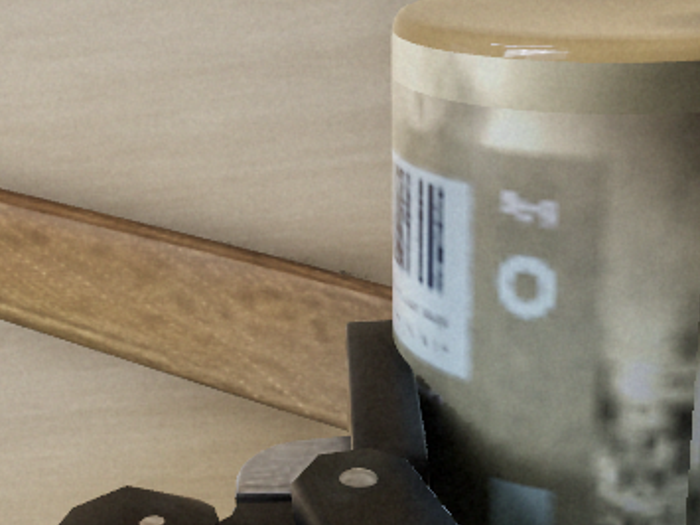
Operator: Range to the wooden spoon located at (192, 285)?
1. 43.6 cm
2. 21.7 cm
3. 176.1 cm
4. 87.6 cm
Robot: 2. 21.7 cm
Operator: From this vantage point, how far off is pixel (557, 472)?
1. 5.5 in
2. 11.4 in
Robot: 1. 5.5 in
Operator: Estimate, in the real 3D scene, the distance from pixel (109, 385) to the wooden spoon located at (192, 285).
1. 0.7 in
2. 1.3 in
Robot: 2. 1.3 in
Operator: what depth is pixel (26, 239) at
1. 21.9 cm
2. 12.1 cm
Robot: 1. 21.9 cm
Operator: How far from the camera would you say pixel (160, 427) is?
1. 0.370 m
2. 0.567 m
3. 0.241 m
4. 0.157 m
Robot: 3. 0.241 m
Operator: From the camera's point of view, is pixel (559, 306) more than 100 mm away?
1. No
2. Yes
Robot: 2. Yes
